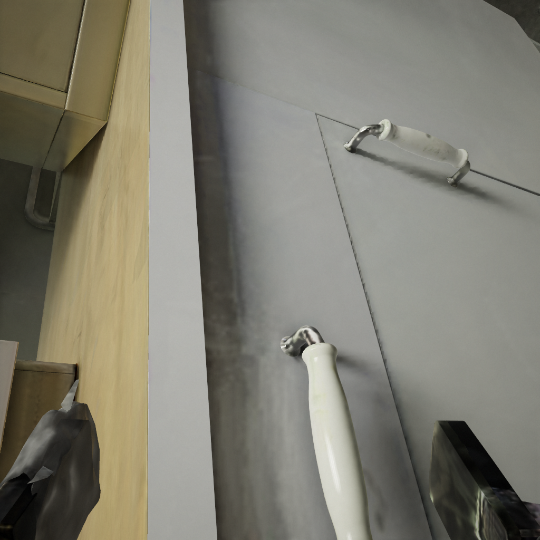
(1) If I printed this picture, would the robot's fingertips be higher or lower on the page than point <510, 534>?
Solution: Higher.
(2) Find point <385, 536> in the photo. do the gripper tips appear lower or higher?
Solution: Higher.
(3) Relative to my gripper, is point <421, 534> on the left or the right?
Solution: Right.
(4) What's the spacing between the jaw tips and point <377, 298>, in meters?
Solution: 0.226 m.
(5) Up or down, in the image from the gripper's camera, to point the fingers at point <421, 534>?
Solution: Down.
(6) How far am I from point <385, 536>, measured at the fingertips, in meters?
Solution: 0.152 m.
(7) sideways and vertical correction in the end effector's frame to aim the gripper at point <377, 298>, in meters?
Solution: Right by 0.077 m; down by 0.027 m.
